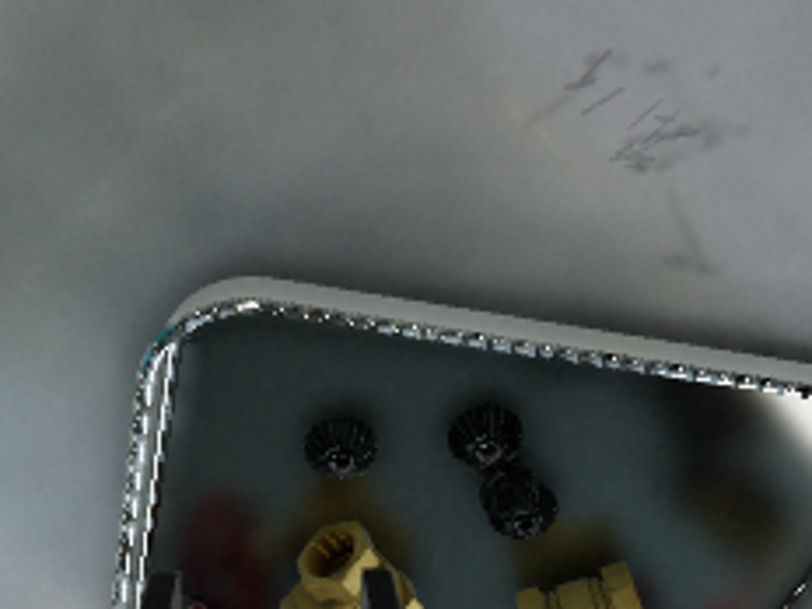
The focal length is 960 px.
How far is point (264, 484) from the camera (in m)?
0.290
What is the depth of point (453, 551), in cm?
31.0
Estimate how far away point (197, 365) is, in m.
0.261
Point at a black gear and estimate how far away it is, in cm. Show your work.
Pixel: (470, 428)
Edge pixels: (448, 443), (521, 428)
Span in the image = √((521 − 448)² + (443 − 428)²) = 75 px
Actual span ≈ 2.0 cm
Depth = focal length × actual span ÷ span in the image = 960 × 2.0 ÷ 75 = 25.6 cm
